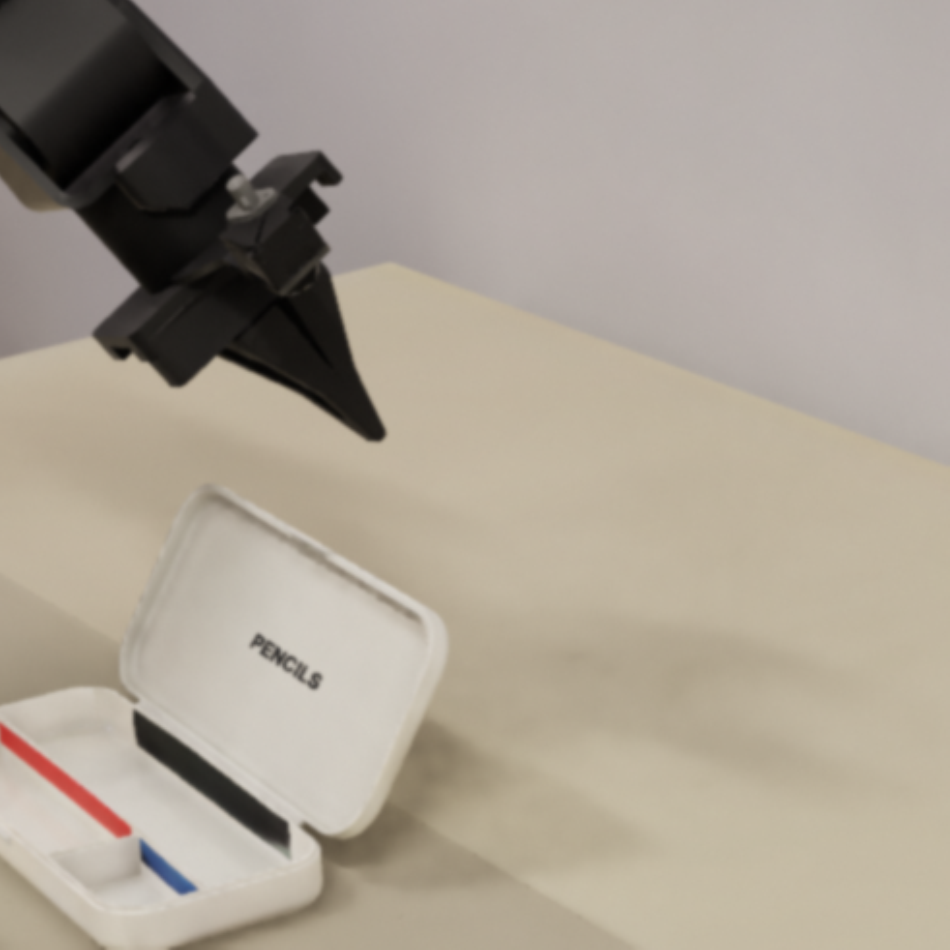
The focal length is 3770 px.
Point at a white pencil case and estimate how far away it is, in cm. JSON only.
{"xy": [337, 699], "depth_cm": 137.5}
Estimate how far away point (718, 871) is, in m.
1.330
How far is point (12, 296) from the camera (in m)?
2.735
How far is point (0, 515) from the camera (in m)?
1.754
